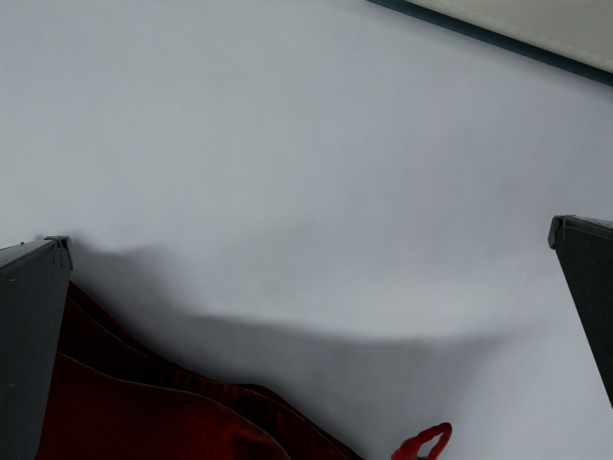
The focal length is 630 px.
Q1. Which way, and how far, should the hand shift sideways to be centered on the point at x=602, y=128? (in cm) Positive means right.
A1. 9.4

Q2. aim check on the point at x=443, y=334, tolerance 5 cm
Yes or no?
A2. No.

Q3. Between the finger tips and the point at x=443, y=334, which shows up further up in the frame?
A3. The finger tips.

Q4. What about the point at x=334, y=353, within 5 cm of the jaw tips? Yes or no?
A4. No.

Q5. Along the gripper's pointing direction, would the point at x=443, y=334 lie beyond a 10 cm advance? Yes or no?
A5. No.

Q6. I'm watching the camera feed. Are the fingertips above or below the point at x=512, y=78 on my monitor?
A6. Below.

